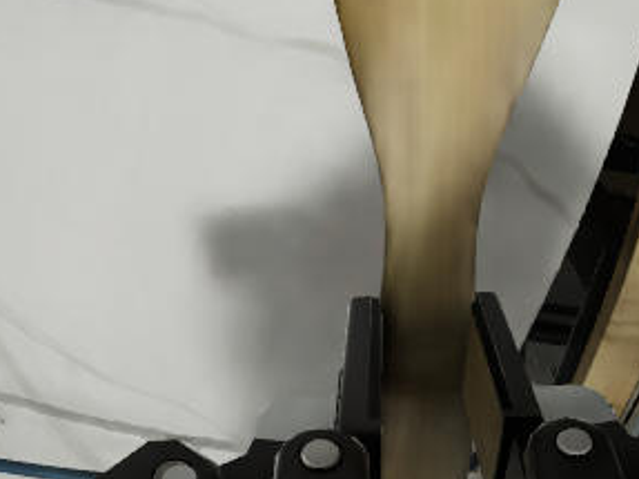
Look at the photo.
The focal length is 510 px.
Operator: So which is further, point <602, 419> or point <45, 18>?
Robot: point <45, 18>
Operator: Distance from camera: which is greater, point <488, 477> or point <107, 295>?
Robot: point <107, 295>
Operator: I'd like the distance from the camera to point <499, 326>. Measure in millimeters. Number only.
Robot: 85
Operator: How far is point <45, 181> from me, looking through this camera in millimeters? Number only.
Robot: 203
